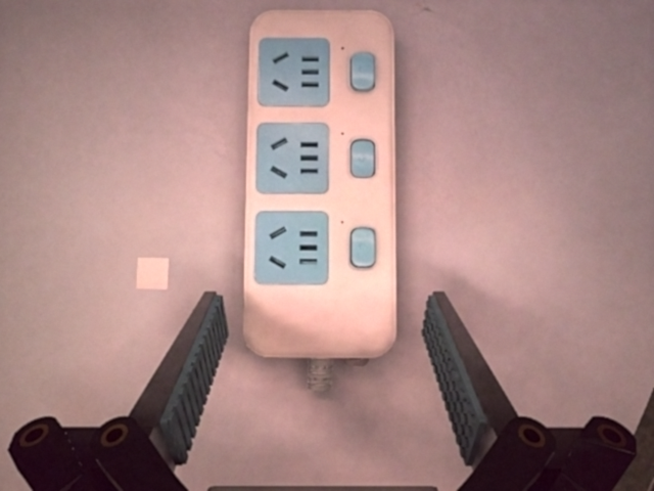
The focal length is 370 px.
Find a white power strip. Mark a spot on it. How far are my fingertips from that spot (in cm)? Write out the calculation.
Where the fingertips would meet: at (324, 294), depth ≈ 17.3 cm
White power strip: at (313, 56), depth ≈ 17.6 cm
Forward = object depth − fingertip depth = 17.6 − 17.3 = 0.3 cm
Right of the fingertips ≈ -0.6 cm
Down from the fingertips ≈ -11.3 cm
Distance = √(forward² + right² + down²) = √(0.3² + (-0.6)² + (-11.3)²) = 11.3 cm
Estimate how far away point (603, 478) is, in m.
0.084
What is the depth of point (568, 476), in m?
0.084
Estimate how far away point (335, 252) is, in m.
0.169
